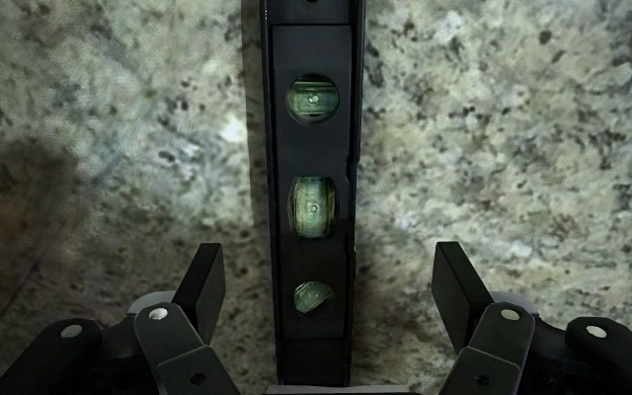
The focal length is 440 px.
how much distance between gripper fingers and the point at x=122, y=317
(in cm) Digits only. 12.9
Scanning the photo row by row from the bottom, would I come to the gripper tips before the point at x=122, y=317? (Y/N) N
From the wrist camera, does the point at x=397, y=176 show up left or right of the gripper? right
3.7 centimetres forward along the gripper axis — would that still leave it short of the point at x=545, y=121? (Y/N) Y
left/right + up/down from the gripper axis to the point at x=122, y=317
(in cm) left by 10.5 and down by 6.2
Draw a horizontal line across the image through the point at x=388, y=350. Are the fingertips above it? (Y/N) Y
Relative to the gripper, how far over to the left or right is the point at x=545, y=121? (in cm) right by 9.6
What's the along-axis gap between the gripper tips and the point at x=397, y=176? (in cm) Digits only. 4.6
